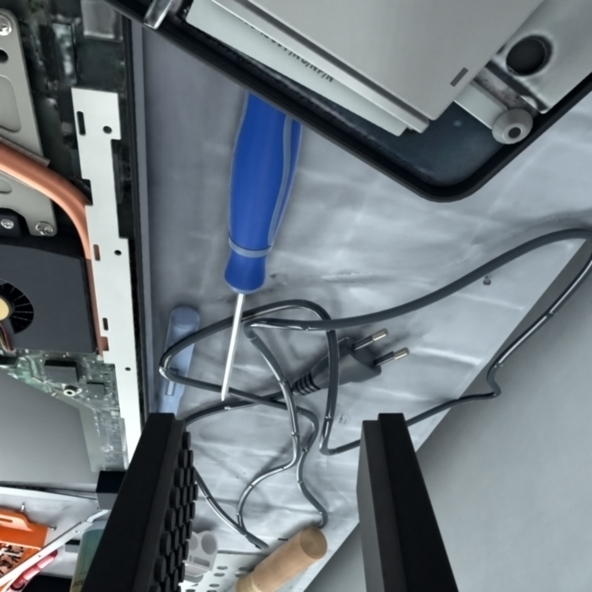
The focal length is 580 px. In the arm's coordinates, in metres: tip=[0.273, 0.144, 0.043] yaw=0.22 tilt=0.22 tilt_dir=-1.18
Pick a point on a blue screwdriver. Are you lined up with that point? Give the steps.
Blue screwdriver: pixel (256, 142)
Where the gripper would land: (271, 151)
Offset right in the image ~ -0.004 m
Offset up in the image ~ 0.003 m
Image right, in the arm's axes = (cos(yaw), sin(yaw)) = (cos(0.22), sin(0.22)) = (0.976, 0.218)
Image up, in the arm's axes = (-sin(yaw), cos(yaw)) = (-0.218, 0.976)
Move = offset right * image right + offset up * image up = -0.004 * (0.976, 0.218) + 0.003 * (-0.218, 0.976) = (-0.005, 0.002) m
New position = tip + move = (0.273, 0.144) + (-0.005, 0.002) = (0.268, 0.146) m
Distance to move = sqrt((-0.005)**2 + 0.002**2) = 0.005 m
Lined up (within 0.02 m)? 0.005 < 0.02, so yes
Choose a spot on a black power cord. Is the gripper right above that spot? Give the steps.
Black power cord: pixel (355, 365)
Where the gripper would land: (271, 151)
Offset right in the image ~ 0.036 m
Offset up in the image ~ -0.123 m
Image right, in the arm's axes = (cos(yaw), sin(yaw)) = (cos(0.22), sin(0.22)) = (0.976, 0.218)
Image up, in the arm's axes = (-sin(yaw), cos(yaw)) = (-0.218, 0.976)
Move = offset right * image right + offset up * image up = 0.036 * (0.976, 0.218) + (-0.123) * (-0.218, 0.976) = (0.062, -0.112) m
New position = tip + move = (0.273, 0.144) + (0.062, -0.112) = (0.335, 0.032) m
Distance to move = sqrt(0.062**2 + (-0.112)**2) = 0.128 m
Lined up (within 0.02 m)? 0.128 >= 0.02, so no
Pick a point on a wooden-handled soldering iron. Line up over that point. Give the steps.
Wooden-handled soldering iron: pixel (311, 541)
Where the gripper would land: (271, 151)
Offset right in the image ~ 0.019 m
Offset up in the image ~ -0.339 m
Image right, in the arm's axes = (cos(yaw), sin(yaw)) = (cos(0.22), sin(0.22)) = (0.976, 0.218)
Image up, in the arm's axes = (-sin(yaw), cos(yaw)) = (-0.218, 0.976)
Move = offset right * image right + offset up * image up = 0.019 * (0.976, 0.218) + (-0.339) * (-0.218, 0.976) = (0.092, -0.327) m
New position = tip + move = (0.273, 0.144) + (0.092, -0.327) = (0.365, -0.183) m
Distance to move = sqrt(0.092**2 + (-0.327)**2) = 0.340 m
Lined up already (within 0.02 m)? 0.340 >= 0.02, so no
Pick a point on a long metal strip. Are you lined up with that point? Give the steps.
Long metal strip: pixel (18, 570)
Where the gripper would land: (271, 151)
Offset right in the image ~ -0.204 m
Offset up in the image ~ -0.362 m
Image right, in the arm's axes = (cos(yaw), sin(yaw)) = (cos(0.22), sin(0.22)) = (0.976, 0.218)
Image up, in the arm's axes = (-sin(yaw), cos(yaw)) = (-0.218, 0.976)
Move = offset right * image right + offset up * image up = -0.204 * (0.976, 0.218) + (-0.362) * (-0.218, 0.976) = (-0.120, -0.398) m
New position = tip + move = (0.273, 0.144) + (-0.120, -0.398) = (0.153, -0.254) m
Distance to move = sqrt((-0.120)**2 + (-0.398)**2) = 0.416 m
Lined up (within 0.02 m)? 0.416 >= 0.02, so no
